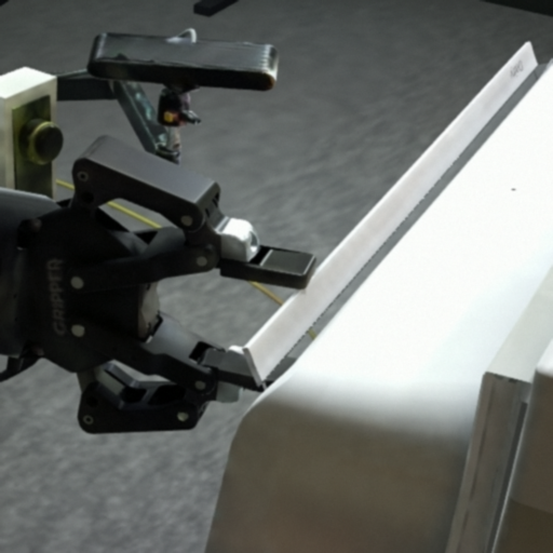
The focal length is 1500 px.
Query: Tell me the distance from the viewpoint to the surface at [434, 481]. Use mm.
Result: 532 mm.
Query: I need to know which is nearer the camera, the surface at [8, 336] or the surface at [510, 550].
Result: The surface at [510, 550].
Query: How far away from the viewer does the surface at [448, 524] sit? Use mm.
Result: 541 mm.
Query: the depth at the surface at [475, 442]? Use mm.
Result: 510 mm.
